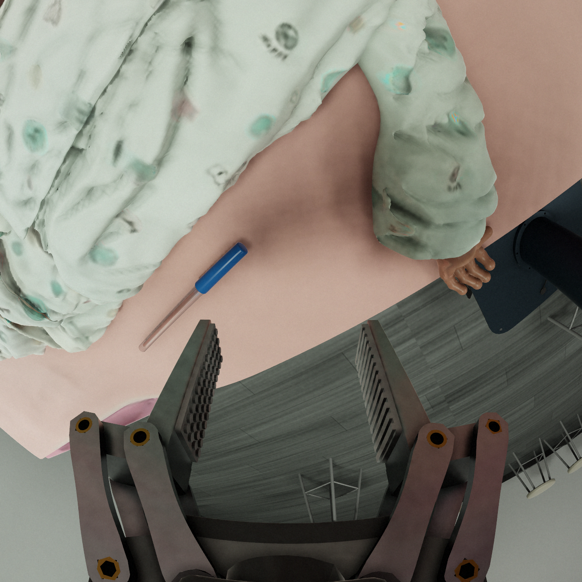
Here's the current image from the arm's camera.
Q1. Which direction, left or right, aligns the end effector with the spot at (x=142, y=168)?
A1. Left.

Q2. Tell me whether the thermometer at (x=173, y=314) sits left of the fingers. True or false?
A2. True.

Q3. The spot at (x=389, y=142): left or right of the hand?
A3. Right.

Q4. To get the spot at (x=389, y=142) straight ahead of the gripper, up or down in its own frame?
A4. Up.

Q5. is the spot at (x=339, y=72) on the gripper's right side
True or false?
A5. True.

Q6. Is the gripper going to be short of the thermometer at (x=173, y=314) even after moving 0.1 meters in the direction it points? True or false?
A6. False.

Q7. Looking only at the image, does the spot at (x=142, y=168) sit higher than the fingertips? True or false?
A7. True.

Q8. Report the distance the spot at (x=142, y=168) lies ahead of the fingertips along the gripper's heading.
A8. 8 millimeters.

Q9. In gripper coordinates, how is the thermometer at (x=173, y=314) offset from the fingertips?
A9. Left 80 millimeters; down 28 millimeters; forward 56 millimeters.

